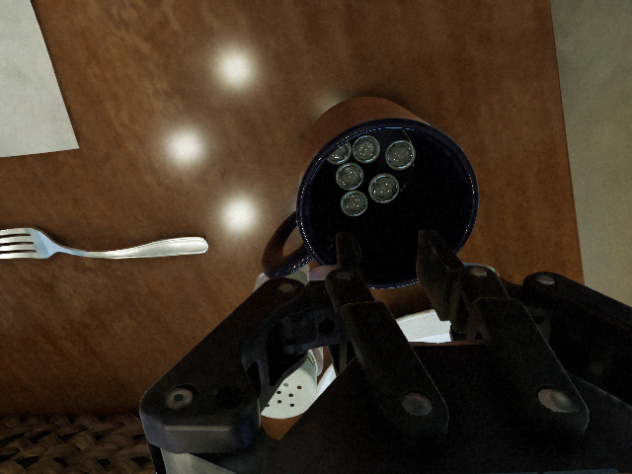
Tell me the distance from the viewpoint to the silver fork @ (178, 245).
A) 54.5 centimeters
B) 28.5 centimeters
B
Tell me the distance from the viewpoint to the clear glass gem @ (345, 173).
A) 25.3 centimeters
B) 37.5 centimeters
A
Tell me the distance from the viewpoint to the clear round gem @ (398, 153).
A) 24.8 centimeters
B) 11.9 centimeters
A
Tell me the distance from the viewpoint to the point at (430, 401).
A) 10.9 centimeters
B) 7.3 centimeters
B
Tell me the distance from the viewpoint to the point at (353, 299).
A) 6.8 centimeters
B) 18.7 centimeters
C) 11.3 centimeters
C
